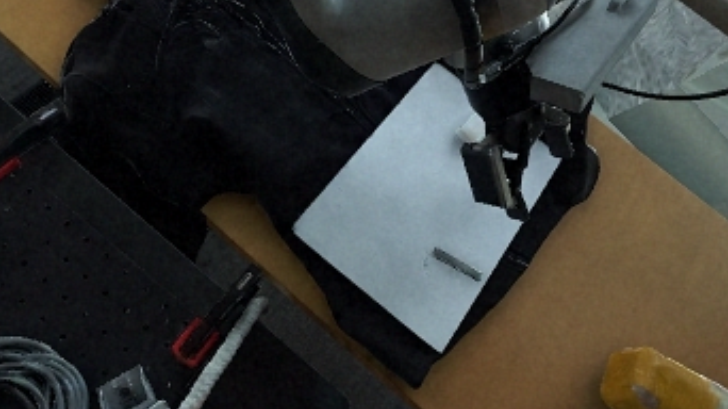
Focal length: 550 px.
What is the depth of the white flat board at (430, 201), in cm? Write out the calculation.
Physical size ≈ 20.0 cm
Edge pixels: (362, 145), (499, 259)
Apparent size = √((499 − 362)² + (259 − 145)²) = 178 px
Depth = focal length × physical size / apparent size = 550 × 20.0 / 178 = 61.8 cm
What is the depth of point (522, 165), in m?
0.485
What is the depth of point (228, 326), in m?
0.542
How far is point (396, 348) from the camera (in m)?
0.548
